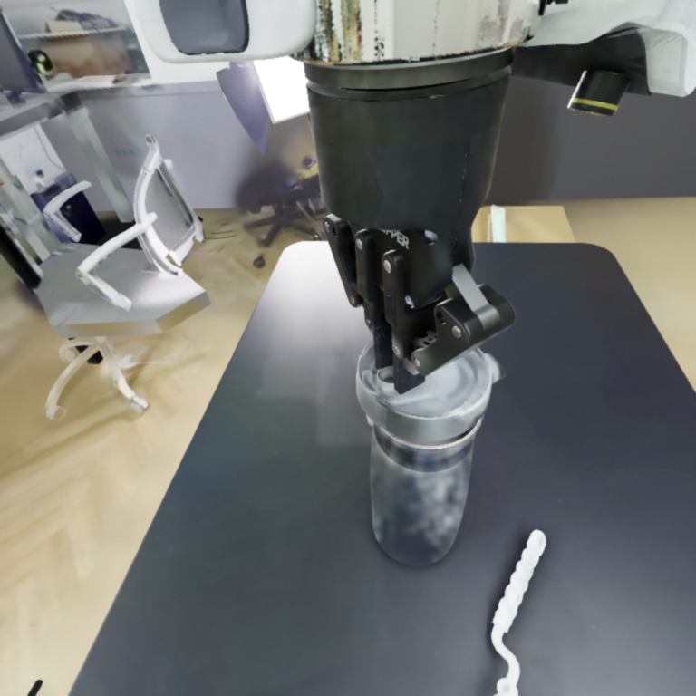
**Question:** How far does point (537, 681) lie from the point of view of this shot? (in inches) Answer in a sentence.
**Answer:** Point (537, 681) sits about 13.6 inches away.

**Question:** How far does point (364, 681) lie from the point of view of this shot? (in inches) Answer in a sentence.
**Answer:** Point (364, 681) sits about 13.9 inches away.

**Question:** How far does point (503, 6) lie from the point of view of this shot? (in inches) Answer in a sentence.
**Answer:** Point (503, 6) sits about 4.2 inches away.

